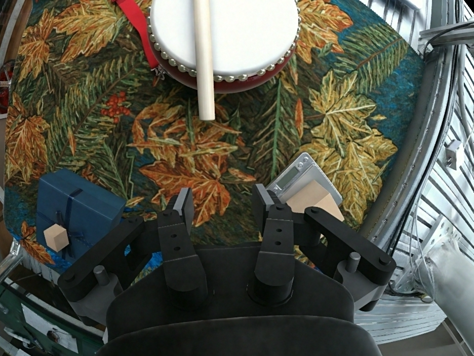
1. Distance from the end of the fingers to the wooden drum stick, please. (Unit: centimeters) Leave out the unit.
9.7
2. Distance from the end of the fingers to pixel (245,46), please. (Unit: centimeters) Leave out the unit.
15.4
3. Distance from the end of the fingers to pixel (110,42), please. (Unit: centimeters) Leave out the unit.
31.8
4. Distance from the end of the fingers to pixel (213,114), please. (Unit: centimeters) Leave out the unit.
9.0
